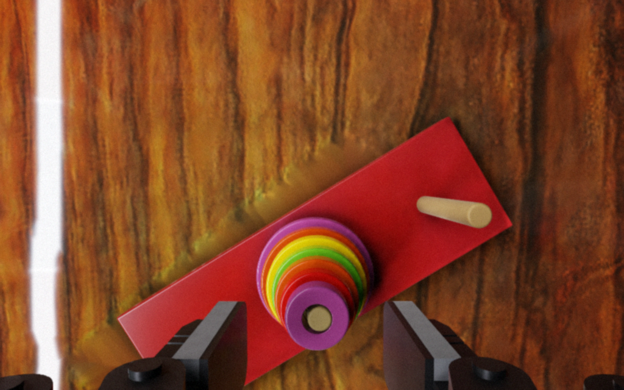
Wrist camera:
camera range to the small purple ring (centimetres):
12.5
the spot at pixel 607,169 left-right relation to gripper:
right
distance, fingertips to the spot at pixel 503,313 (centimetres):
13.6
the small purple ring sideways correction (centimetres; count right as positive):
-0.7
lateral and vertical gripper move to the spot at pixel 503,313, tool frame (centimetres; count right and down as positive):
(9.4, 2.4)
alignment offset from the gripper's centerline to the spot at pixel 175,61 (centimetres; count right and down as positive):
(-6.7, -9.9)
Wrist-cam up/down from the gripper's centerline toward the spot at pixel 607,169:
up
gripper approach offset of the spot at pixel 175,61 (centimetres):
9.4
